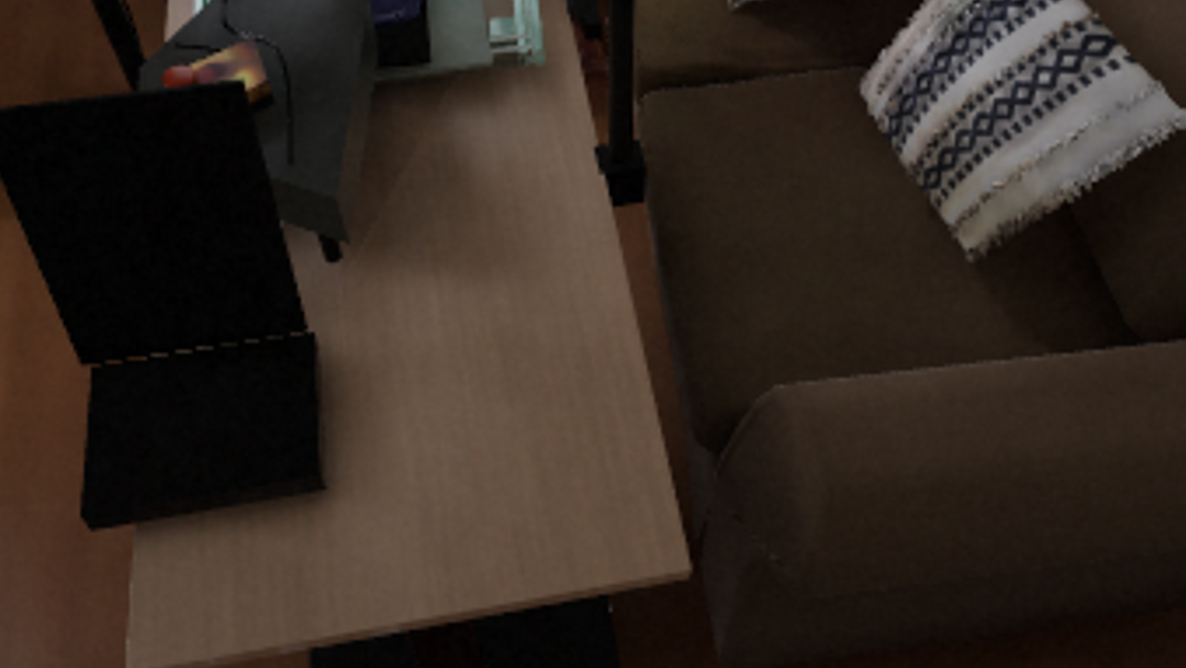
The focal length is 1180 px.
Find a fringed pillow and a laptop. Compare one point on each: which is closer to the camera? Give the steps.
Fringed pillow: at (1009, 33), depth ≈ 184.3 cm
Laptop: at (169, 229), depth ≈ 133.6 cm
Depths: 133.6 < 184.3
Answer: laptop
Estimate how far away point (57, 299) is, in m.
1.362
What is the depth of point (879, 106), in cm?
206.9
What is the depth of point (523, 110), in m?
1.745
